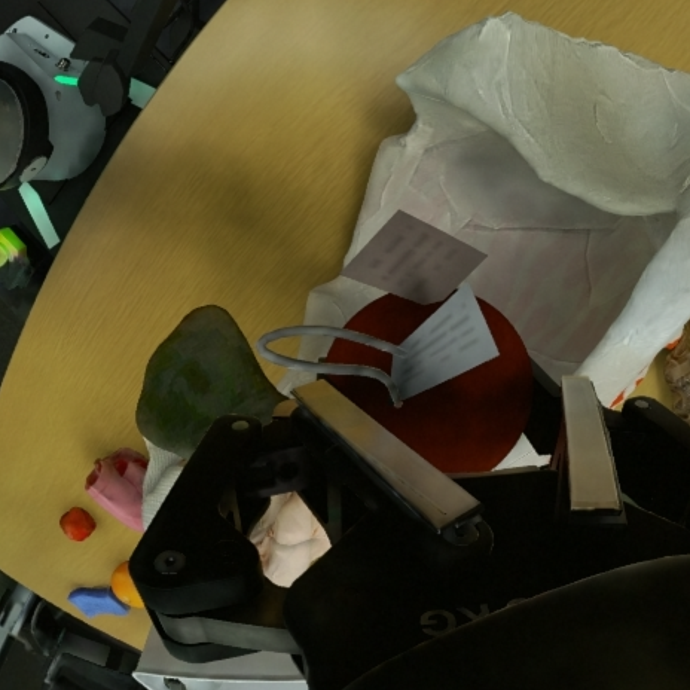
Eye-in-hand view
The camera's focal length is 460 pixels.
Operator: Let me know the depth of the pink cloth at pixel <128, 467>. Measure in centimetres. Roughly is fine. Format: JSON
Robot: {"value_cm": 47}
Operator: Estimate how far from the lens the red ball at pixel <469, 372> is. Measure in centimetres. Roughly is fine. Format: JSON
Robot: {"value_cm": 12}
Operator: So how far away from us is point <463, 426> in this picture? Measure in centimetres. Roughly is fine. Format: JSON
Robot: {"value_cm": 12}
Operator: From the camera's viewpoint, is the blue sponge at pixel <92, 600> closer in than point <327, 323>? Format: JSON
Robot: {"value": false}
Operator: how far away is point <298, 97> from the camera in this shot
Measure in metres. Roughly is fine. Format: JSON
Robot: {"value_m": 0.33}
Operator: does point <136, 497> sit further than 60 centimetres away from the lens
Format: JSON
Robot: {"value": false}
